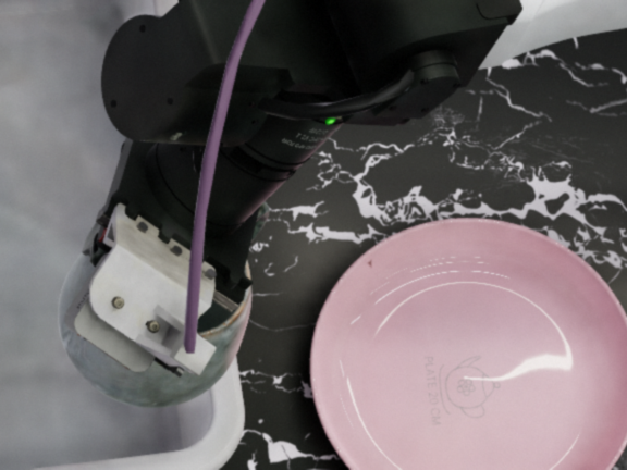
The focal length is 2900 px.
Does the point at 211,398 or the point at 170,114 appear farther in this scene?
the point at 211,398

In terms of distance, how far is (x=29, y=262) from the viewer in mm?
1777

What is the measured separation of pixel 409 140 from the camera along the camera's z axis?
1.830 meters

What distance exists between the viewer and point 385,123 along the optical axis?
1.330m

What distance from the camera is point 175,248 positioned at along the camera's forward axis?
1367 millimetres

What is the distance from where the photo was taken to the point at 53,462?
1.726 meters

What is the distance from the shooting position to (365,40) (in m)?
1.288

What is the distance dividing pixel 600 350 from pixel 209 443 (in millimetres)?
290

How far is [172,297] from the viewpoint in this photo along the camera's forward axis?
133.2cm

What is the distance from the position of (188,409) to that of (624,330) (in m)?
0.272

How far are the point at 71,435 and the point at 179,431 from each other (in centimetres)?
6.5

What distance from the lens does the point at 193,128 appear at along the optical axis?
1293mm

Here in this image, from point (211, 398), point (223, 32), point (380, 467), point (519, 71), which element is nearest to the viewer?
point (223, 32)

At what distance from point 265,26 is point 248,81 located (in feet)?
0.087

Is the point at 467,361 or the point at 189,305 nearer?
the point at 189,305

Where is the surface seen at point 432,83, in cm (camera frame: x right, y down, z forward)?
(5.3, -6.8, 128.9)

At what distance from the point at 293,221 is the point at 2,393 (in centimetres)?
21.2

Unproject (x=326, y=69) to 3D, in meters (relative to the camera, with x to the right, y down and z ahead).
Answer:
(0.006, -0.075, 1.313)

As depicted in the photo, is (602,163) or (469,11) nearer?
(469,11)

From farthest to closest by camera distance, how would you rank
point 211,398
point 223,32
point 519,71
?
point 519,71, point 211,398, point 223,32

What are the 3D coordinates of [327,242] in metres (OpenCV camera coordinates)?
(0.008, 0.004, 1.798)

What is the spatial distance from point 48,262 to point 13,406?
9.6 centimetres

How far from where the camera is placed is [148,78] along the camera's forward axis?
4.237 feet
